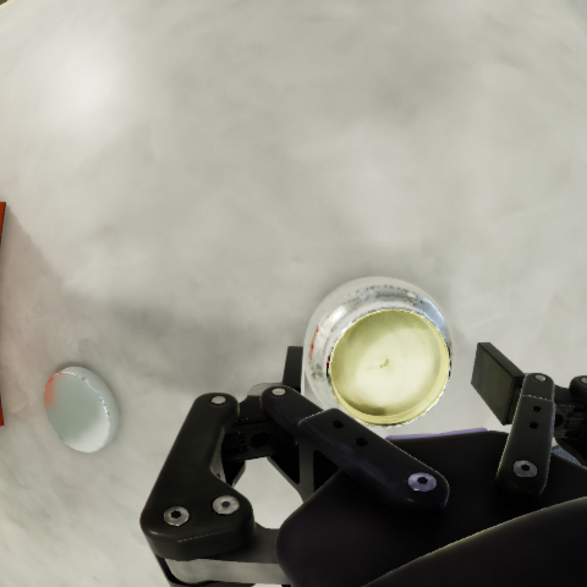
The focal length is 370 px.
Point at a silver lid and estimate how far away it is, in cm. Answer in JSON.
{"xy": [87, 401], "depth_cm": 20.9}
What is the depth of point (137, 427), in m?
0.23
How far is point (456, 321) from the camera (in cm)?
22.4
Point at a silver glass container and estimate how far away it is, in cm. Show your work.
Pixel: (387, 363)
Edges: (309, 319), (449, 381)
Span in the image = √((449 − 309)² + (381 − 319)²) = 153 px
True span ≈ 7.6 cm
Depth = focal length × true span ÷ span in the image = 370 × 7.6 ÷ 153 = 18.4 cm
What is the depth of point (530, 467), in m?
0.07
